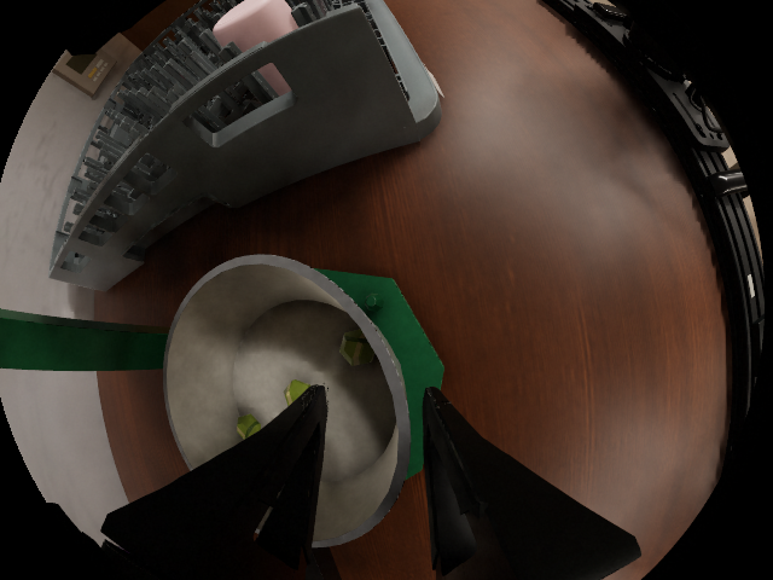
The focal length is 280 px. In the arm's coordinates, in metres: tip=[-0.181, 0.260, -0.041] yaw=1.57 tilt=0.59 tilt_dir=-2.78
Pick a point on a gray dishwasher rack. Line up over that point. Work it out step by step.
Gray dishwasher rack: at (326, 58)
Going straight down, the gripper lands at: (395, 383)
Gap right in the picture ≈ -0.021 m
Gap up in the picture ≈ 0.146 m
Picture right, in the arm's axes = (cos(yaw), sin(yaw)) = (cos(1.57), sin(1.57)) = (0.001, 1.000)
Picture up, in the arm's axes = (-sin(yaw), cos(yaw)) = (-1.000, 0.001)
Move = gap right × picture right + gap up × picture up = -0.021 × (0.001, 1.000) + 0.146 × (-1.000, 0.001) = (-0.146, -0.021) m
Target = tip + move = (-0.181, 0.260) + (-0.146, -0.021) = (-0.327, 0.239) m
Length of the move = √((-0.146)² + (-0.021)²) = 0.148 m
Already lined up (within 0.02 m)? 0.148 ≥ 0.02, so no
